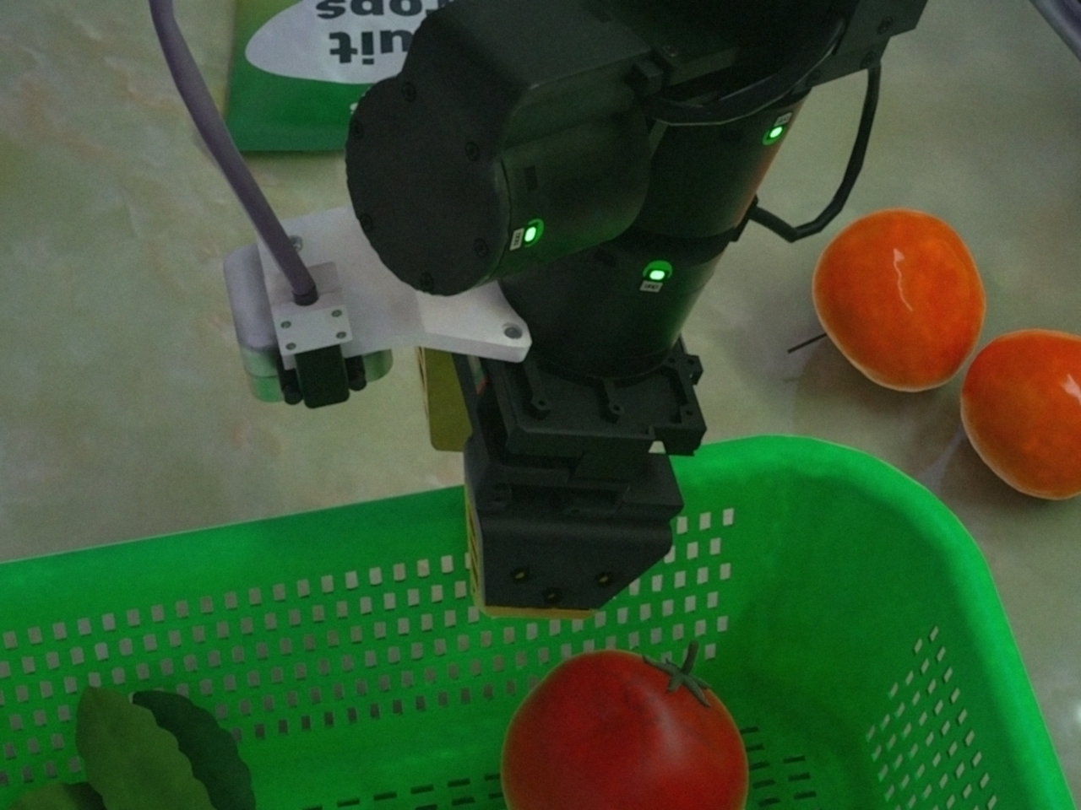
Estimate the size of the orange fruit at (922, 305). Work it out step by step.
True span ≈ 6.0 cm
Opposite edges: (814, 269), (982, 325)
Span in the image = √((982 - 814)² + (325 - 269)²) = 177 px
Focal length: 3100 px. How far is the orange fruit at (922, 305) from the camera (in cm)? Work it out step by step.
Depth = focal length · true span / span in the image = 3100 · 6.0 / 177 = 105.1 cm
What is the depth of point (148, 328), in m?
1.087
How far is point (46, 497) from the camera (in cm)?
104.4
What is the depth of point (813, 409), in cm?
107.4
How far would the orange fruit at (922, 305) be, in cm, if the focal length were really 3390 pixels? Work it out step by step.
Depth = focal length · true span / span in the image = 3390 · 6.0 / 177 = 114.9 cm
